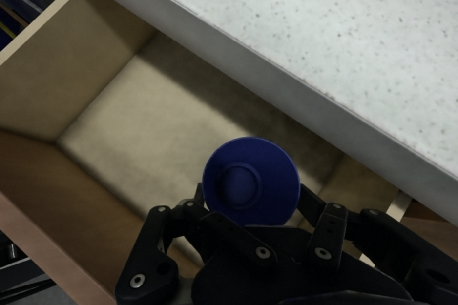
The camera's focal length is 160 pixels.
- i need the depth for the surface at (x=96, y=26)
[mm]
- Roughly 204 mm
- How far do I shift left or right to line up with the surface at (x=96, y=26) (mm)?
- Left: 186 mm
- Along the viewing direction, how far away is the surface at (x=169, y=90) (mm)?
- Roughly 262 mm
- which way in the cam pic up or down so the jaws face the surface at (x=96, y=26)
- Up
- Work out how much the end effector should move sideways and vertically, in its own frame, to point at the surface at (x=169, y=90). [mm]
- Left: 109 mm / up: 108 mm
